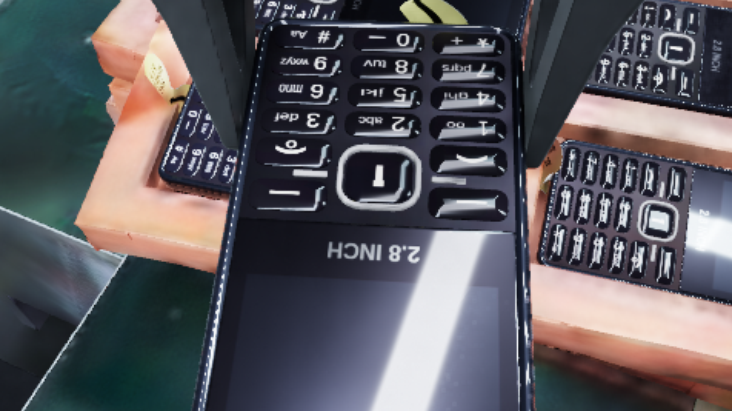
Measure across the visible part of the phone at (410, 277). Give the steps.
True size ≈ 5.4 cm
Edges: (215, 277), (530, 277)
Size in pixels = 530 - 215 = 315 px
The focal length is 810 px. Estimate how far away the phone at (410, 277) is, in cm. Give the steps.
Depth = focal length * true size / size in pixels = 810 * 5.4 / 315 = 13.9 cm
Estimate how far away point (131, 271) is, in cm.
42.7
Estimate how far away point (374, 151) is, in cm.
15.3
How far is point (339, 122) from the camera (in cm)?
15.6
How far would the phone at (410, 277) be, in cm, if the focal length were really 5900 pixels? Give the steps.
Depth = focal length * true size / size in pixels = 5900 * 5.4 / 315 = 101.1 cm
